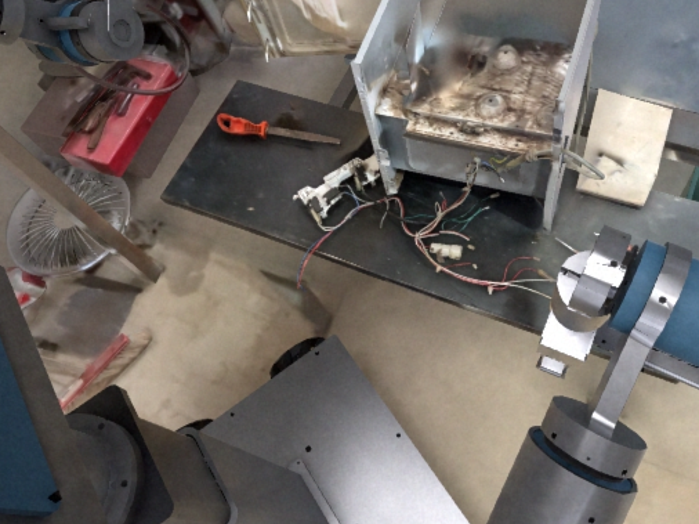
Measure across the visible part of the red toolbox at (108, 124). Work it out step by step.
Real span ≈ 23.0 cm
Edge pixels: (76, 112), (144, 138)
Apparent span = √((144 - 76)² + (138 - 112)²) = 73 px
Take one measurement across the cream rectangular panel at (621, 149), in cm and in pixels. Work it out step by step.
Real span ≈ 11.8 cm
Edge pixels: (586, 141), (660, 159)
Apparent span = √((660 - 586)² + (159 - 141)²) = 76 px
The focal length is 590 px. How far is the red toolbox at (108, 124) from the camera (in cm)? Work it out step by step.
Depth = focal length × real span / apparent span = 590 × 23.0 / 73 = 185.9 cm
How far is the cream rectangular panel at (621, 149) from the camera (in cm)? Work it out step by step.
Depth = focal length × real span / apparent span = 590 × 11.8 / 76 = 91.6 cm
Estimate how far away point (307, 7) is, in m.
1.03
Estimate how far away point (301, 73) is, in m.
2.23
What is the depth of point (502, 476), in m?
1.50
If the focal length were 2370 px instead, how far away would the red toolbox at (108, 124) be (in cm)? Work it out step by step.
Depth = focal length × real span / apparent span = 2370 × 23.0 / 73 = 746.7 cm
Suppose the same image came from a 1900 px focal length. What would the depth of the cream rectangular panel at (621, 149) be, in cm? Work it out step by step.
Depth = focal length × real span / apparent span = 1900 × 11.8 / 76 = 295.0 cm
